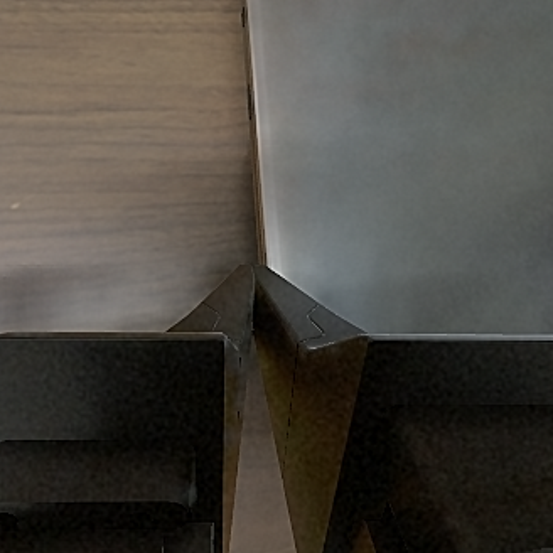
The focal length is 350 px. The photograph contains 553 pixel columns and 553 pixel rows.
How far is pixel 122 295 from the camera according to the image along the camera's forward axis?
111 millimetres

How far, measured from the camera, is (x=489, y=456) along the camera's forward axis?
0.04 metres

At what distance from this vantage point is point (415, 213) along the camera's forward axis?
0.13m

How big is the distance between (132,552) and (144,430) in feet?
0.04

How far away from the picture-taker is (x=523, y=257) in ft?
0.46

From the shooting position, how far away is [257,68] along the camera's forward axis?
0.361ft

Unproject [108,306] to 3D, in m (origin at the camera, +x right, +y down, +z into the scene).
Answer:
(-0.058, 0.009, 0.109)

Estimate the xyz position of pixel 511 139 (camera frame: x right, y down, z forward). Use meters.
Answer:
(0.085, -0.053, 0.140)

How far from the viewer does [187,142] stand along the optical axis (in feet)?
0.39

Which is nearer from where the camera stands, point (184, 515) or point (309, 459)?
point (184, 515)

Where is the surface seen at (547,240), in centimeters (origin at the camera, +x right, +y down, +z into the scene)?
(9.8, -1.5, 14.4)

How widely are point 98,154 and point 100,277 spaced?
0.137ft

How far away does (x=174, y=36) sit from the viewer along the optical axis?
4.59 inches

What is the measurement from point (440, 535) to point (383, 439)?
11mm

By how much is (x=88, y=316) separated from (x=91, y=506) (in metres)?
0.09

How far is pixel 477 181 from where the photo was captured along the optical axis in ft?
0.44

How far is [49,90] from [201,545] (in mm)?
132

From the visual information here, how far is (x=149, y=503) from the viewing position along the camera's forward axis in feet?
0.12

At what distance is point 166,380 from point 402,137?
0.392 ft
